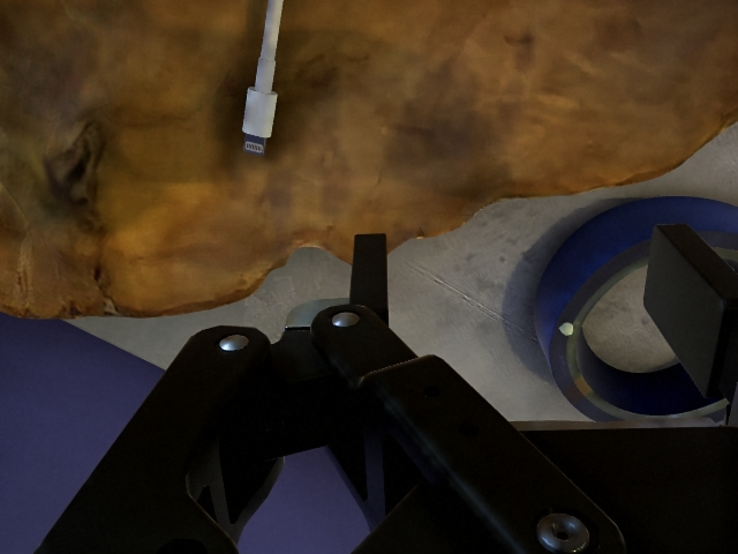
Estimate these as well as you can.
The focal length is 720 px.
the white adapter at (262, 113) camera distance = 216 millimetres
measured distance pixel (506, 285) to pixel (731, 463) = 193 millimetres
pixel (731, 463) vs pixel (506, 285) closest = pixel (731, 463)
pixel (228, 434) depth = 117 millimetres
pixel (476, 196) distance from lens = 212 millimetres
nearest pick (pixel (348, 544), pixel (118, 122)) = pixel (118, 122)
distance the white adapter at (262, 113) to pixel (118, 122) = 42 millimetres
